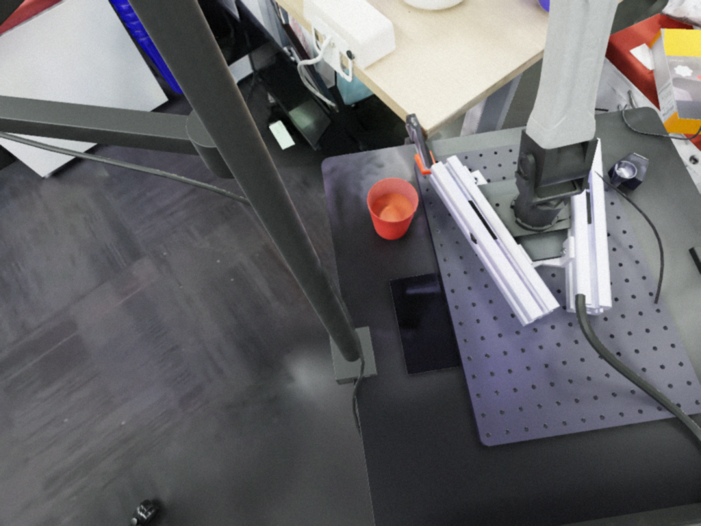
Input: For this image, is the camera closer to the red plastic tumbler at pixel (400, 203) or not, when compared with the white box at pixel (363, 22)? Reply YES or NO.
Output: YES
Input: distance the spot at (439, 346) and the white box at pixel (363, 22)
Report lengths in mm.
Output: Straight line: 575 millimetres.
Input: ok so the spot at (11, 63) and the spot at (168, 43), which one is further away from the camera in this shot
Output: The spot at (11, 63), by depth.
